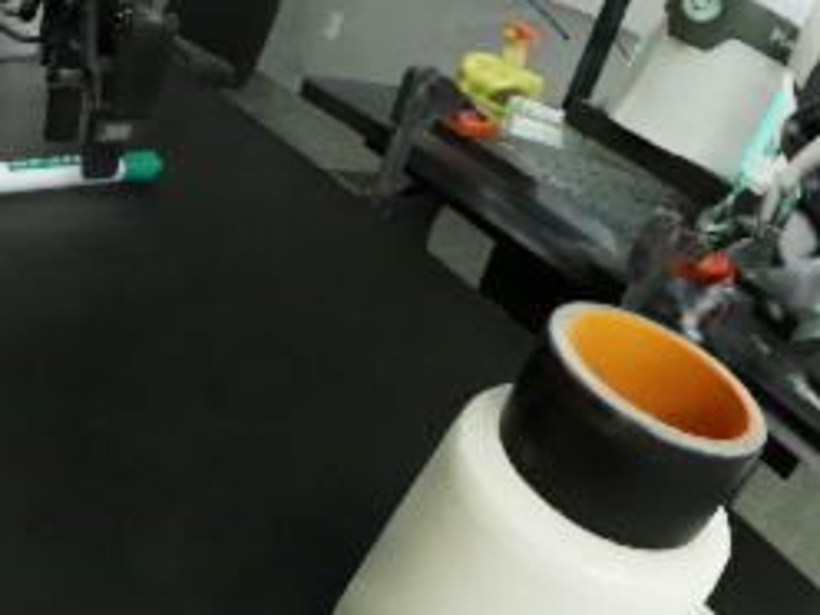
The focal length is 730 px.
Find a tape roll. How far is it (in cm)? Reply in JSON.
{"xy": [646, 461], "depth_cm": 11.2}
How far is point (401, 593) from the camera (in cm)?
14.0
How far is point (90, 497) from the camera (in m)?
0.22
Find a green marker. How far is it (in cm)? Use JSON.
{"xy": [24, 176], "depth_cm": 36.0}
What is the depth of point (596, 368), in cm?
15.0
